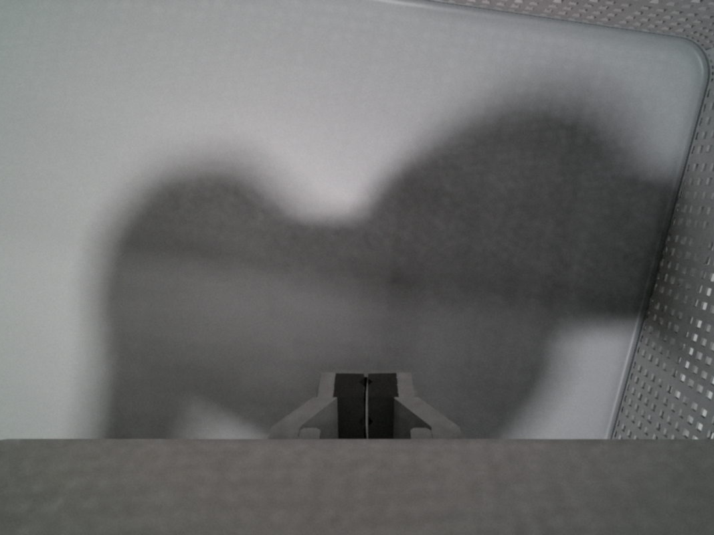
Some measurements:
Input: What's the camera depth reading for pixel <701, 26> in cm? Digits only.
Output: 20.3
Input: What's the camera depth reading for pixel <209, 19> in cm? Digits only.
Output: 22.2
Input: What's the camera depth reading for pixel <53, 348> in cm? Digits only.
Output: 25.9
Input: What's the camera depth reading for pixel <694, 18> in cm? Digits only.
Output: 19.7
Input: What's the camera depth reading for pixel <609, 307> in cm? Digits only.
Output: 24.7
